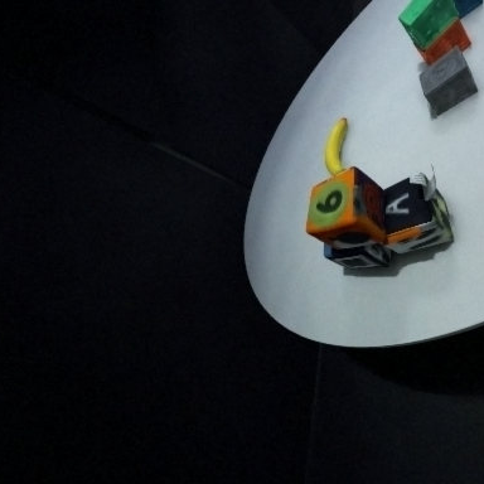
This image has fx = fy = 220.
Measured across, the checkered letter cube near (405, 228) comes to 8.6 cm.
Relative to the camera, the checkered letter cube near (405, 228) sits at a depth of 27.7 cm.
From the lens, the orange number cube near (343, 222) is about 25.7 cm away.
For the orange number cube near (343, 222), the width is 9.8 cm.
